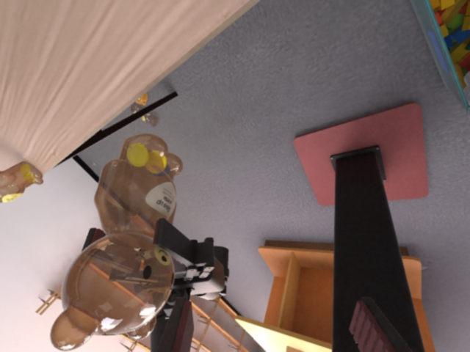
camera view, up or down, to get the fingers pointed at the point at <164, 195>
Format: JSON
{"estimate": "up"}
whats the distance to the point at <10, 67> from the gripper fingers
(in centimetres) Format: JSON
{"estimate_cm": 41.8}
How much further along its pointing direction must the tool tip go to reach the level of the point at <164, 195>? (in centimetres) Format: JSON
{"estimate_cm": 8.6}
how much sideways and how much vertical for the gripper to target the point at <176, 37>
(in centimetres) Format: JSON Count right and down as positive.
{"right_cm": -6.8, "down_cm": -15.6}
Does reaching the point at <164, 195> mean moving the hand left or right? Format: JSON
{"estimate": "left"}
